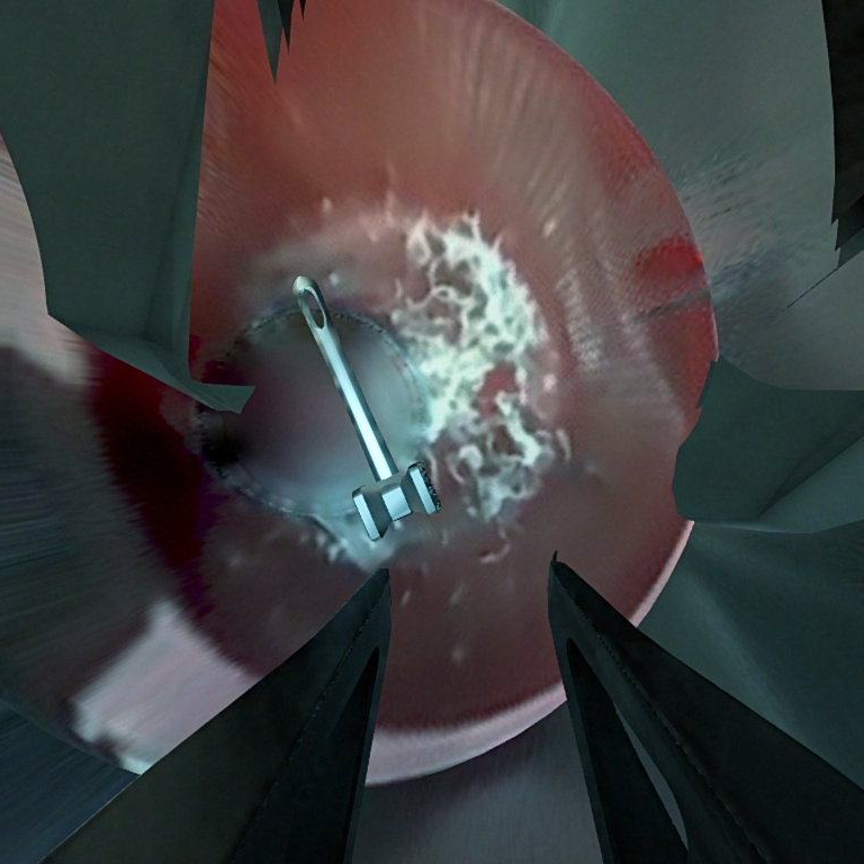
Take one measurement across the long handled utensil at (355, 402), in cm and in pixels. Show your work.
Actual size ≈ 18.5 cm
Opposite edges: (300, 276), (387, 476)
Size in pixels = sqrt((387 - 300)^2 + (476 - 276)^2) = 218 px
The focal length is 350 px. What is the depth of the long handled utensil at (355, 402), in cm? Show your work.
Distance from the camera = focal length * actual size / size in pixels = 350 * 18.5 / 218 = 29.7 cm
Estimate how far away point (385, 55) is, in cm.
20.5
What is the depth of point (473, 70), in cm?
20.2
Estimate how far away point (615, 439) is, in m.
0.265
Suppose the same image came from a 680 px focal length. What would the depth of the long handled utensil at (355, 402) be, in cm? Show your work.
Distance from the camera = focal length * actual size / size in pixels = 680 * 18.5 / 218 = 57.7 cm
